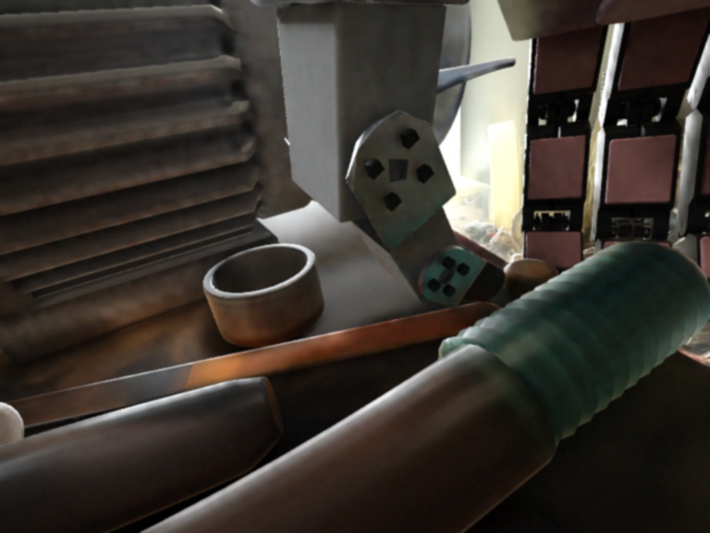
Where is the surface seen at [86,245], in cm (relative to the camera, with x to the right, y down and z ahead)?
(-10.9, -0.8, 14.4)

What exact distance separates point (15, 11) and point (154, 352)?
0.12 metres

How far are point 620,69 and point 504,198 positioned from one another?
1769mm

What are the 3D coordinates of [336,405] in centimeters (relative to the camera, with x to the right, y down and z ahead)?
(-0.6, 4.5, 11.6)

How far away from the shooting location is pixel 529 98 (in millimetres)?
174

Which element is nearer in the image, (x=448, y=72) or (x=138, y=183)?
(x=138, y=183)

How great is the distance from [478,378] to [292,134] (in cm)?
7.6

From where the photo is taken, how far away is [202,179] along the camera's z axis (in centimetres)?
15.1

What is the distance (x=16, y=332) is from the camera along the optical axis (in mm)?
151

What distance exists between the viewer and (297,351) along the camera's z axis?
0.14 meters

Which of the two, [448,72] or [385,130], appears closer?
[385,130]

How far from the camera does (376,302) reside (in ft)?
0.54

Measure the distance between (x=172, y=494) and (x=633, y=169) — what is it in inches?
8.27

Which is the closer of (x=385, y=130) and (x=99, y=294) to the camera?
(x=385, y=130)

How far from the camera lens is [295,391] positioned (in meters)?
0.12

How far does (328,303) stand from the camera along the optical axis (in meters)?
0.17

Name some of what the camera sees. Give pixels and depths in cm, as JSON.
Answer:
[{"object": "metal sleeve", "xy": [284, 278], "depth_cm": 18.0}]

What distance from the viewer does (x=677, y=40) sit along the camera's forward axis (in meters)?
0.14
